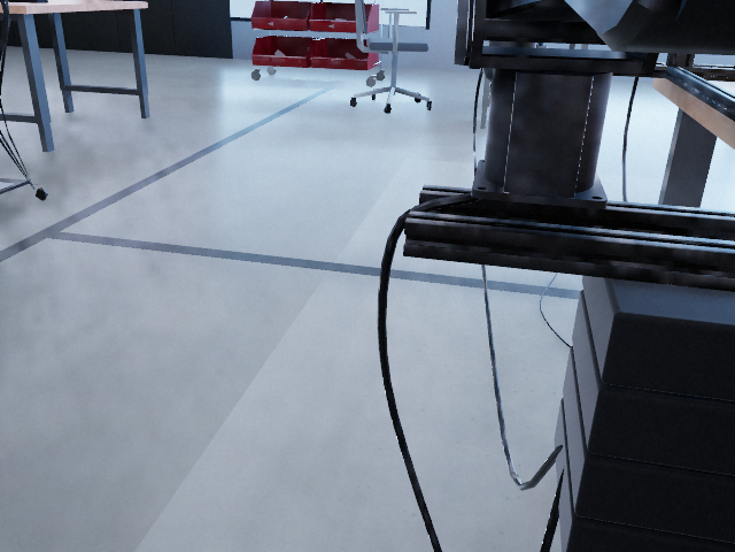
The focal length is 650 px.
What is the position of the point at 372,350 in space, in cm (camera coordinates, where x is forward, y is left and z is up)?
(182.3, -1.5, -20.8)

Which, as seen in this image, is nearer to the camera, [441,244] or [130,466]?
[441,244]

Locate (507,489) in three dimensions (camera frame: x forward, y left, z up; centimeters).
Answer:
(133.2, -28.6, -43.7)

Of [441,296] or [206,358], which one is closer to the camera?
[206,358]

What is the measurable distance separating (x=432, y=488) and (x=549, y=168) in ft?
3.707

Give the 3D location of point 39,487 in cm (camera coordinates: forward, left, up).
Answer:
(129.9, 65.6, -42.2)

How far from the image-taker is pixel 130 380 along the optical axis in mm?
1652

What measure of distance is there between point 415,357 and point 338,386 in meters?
0.258

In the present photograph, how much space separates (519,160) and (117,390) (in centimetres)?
151.0

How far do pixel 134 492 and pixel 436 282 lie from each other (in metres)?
1.258

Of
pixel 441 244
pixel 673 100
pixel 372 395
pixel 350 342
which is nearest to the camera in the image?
pixel 441 244

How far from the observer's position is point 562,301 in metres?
2.141

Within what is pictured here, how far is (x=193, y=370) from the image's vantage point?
1700mm

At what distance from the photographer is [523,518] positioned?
1.261 meters

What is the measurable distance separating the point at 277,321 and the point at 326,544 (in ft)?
2.861

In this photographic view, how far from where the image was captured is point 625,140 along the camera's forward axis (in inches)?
45.86

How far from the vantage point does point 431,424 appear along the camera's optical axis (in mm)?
1520

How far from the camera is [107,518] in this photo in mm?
1230

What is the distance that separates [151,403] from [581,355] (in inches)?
54.01

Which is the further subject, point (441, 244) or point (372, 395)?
point (372, 395)

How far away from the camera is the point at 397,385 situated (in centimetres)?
166.4

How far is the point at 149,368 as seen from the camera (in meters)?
1.704

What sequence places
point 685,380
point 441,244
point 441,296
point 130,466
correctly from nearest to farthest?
point 685,380 < point 441,244 < point 130,466 < point 441,296
